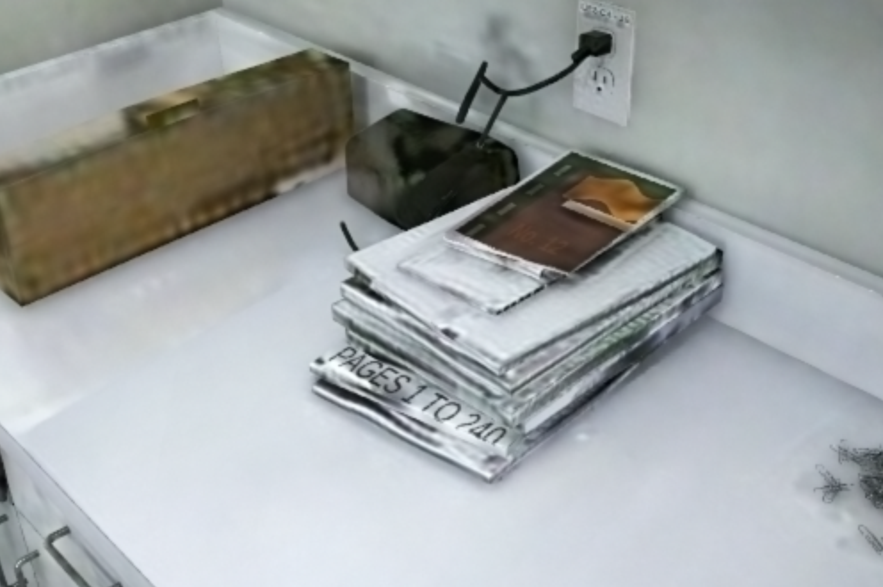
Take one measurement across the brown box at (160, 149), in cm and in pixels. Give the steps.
Physical size ≈ 15.3 cm
Endpoints: (142, 101), (191, 232)
Apparent size = √((191 - 142)² + (232 - 101)²) = 140 px
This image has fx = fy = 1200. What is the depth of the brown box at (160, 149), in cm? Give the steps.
Distance from the camera = focal length · physical size / apparent size = 1200 · 15.3 / 140 = 131.1 cm
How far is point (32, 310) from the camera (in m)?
1.249
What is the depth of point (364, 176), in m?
1.369
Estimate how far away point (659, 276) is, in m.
1.065
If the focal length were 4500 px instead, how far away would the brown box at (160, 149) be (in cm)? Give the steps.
Distance from the camera = focal length · physical size / apparent size = 4500 · 15.3 / 140 = 491.8 cm
